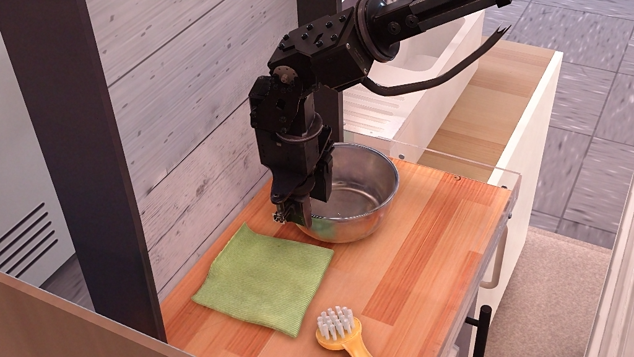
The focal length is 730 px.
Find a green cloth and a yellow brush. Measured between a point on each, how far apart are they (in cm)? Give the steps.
Green cloth: pixel (277, 302), depth ~ 64.4 cm
Yellow brush: pixel (348, 329), depth ~ 59.6 cm
Difference across the image ~ 6.3 cm
Depth difference = 64.4 - 59.6 = 4.8 cm
Straight-line distance = sqrt(difference across the image**2 + depth difference**2) = sqrt(6.3**2 + 4.8**2) = 7.9 cm
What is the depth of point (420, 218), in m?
0.730
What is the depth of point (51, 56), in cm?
43.4
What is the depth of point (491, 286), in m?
0.969
